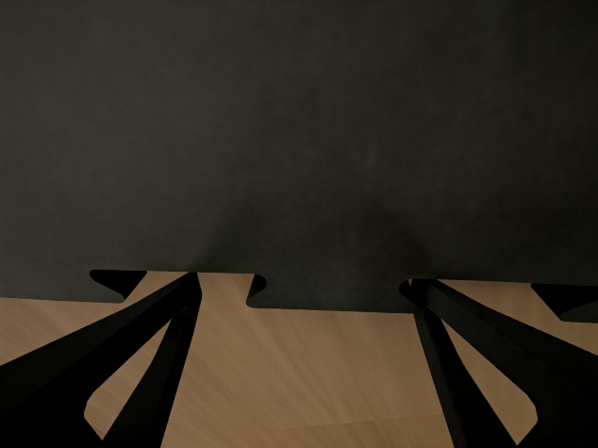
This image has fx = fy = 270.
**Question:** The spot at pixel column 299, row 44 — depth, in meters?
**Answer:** 0.06 m.

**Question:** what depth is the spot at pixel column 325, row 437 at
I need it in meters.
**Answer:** 0.25 m.

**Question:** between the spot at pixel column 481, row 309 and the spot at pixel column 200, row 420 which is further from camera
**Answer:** The spot at pixel column 200, row 420.

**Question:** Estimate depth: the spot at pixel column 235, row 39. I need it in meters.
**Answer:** 0.06 m.

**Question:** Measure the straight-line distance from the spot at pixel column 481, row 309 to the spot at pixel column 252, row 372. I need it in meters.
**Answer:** 0.17 m.

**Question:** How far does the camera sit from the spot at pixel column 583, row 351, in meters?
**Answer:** 0.06 m.

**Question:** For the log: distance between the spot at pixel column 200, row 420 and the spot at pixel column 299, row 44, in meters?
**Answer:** 0.31 m.

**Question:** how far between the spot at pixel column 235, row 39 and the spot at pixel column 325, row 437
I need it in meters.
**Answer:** 0.31 m.

